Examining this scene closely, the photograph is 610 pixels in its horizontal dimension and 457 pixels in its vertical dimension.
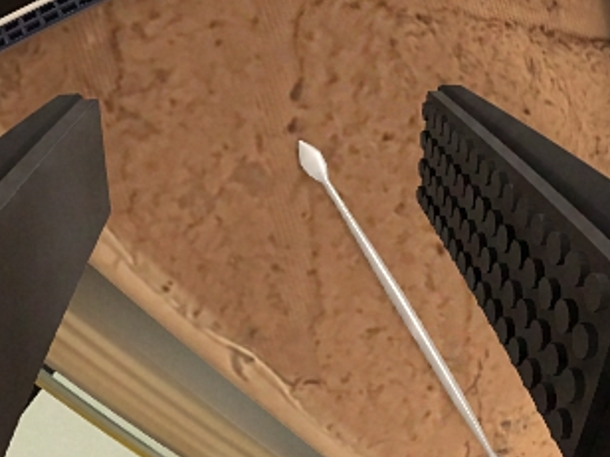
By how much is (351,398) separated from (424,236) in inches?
2.26

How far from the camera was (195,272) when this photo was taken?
7.45 inches

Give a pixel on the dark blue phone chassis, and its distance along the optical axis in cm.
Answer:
(28, 28), 16.3 cm

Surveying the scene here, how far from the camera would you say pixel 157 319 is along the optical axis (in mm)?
192

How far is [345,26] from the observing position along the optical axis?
18.5 cm

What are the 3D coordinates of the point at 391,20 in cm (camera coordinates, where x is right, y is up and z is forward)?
(2.6, 6.2, 18.8)

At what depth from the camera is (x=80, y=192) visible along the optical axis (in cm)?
8.7

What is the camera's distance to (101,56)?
173 millimetres

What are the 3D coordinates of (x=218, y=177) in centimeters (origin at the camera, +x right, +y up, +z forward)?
(-2.5, 1.5, 18.6)

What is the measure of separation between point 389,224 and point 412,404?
6.3cm

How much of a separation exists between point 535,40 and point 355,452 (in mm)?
149

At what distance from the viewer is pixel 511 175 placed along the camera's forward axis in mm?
70

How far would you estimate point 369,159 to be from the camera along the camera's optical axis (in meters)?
0.194

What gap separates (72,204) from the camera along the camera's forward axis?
83 mm
